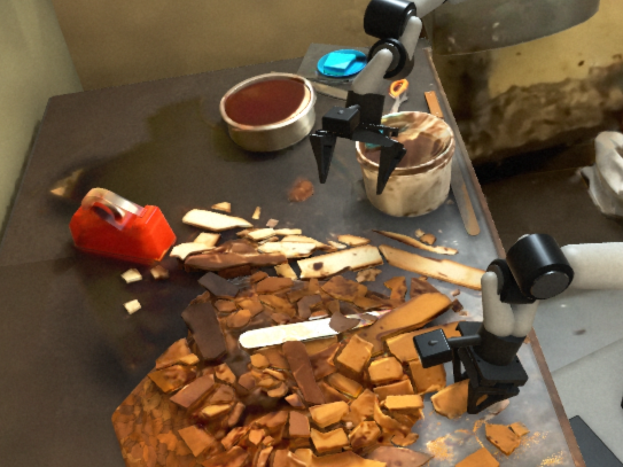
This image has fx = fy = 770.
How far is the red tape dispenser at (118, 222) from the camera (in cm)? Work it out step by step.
True size: about 18.8 cm
Edge pixels: (73, 214), (174, 233)
Size in pixels = sqrt((174 - 73)^2 + (233 - 214)^2) = 103 px
Depth = focal length * true size / size in pixels = 770 * 18.8 / 103 = 140.5 cm
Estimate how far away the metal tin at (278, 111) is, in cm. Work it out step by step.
True size: about 20.1 cm
Edge pixels: (219, 111), (314, 111)
Size in pixels = 314 - 219 = 95 px
Depth = focal length * true size / size in pixels = 770 * 20.1 / 95 = 162.9 cm
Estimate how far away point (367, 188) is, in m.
1.41
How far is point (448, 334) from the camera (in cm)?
115.6
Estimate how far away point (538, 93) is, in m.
2.49
